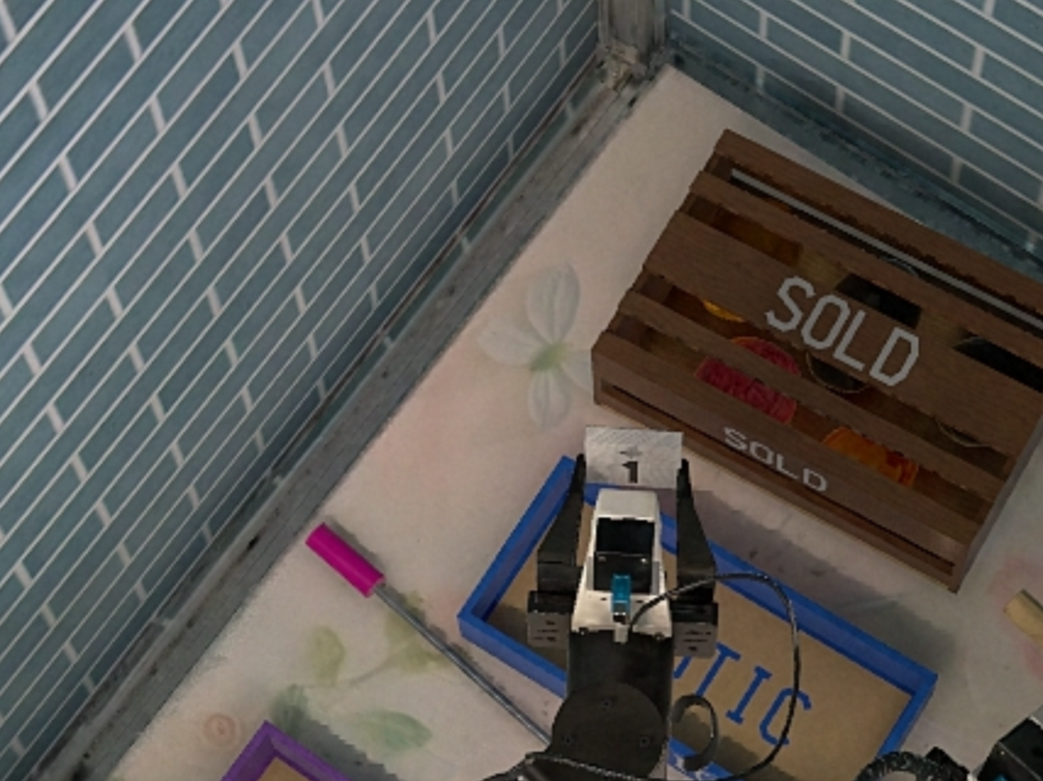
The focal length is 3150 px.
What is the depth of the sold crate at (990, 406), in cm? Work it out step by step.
Physical size ≈ 26.7 cm
Edges: (649, 254), (1031, 456)
Size in the image = sqrt((1031 - 649)^2 + (456 - 254)^2) = 432 px
Depth = focal length * physical size / size in the image = 3150 * 26.7 / 432 = 194.7 cm
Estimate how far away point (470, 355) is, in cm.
209.2
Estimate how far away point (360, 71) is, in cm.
183.0
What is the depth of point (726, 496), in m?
2.035
